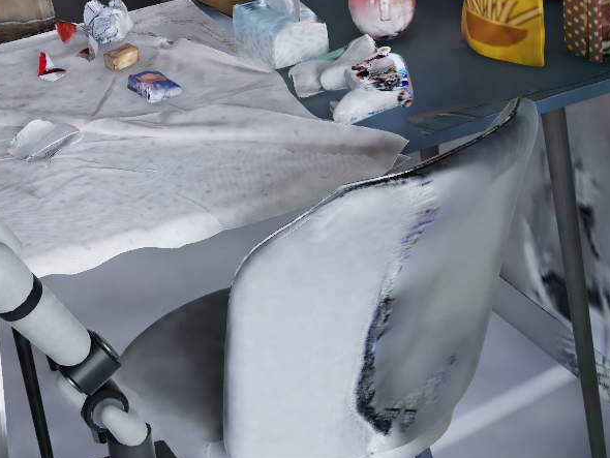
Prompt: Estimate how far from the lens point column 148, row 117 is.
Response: 4.03m

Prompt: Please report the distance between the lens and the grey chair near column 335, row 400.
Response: 3.70m

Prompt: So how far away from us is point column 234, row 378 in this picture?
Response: 3.68m

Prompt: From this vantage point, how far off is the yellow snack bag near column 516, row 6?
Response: 4.08m

